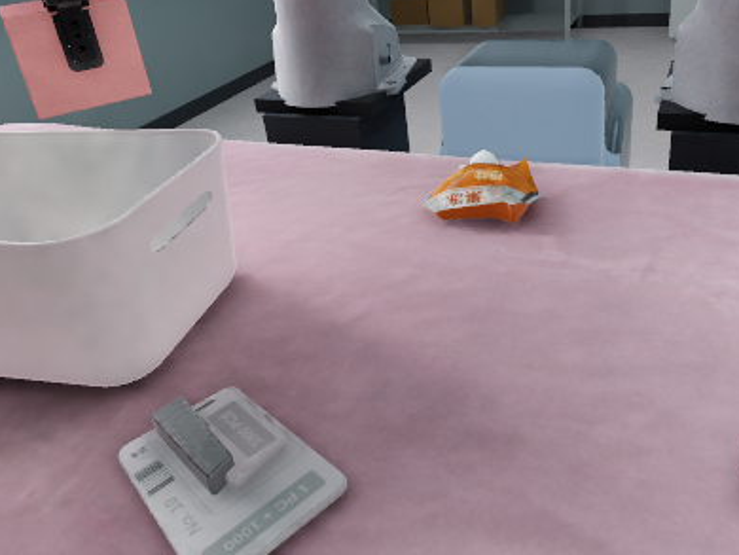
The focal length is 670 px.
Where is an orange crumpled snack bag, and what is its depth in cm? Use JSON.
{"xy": [455, 196], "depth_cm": 55.3}
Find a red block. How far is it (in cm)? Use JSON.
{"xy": [44, 53], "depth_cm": 43.1}
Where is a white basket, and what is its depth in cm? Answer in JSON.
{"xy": [38, 249], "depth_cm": 34.3}
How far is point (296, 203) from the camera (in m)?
0.62
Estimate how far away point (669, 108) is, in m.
0.70
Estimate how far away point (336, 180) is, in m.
0.66
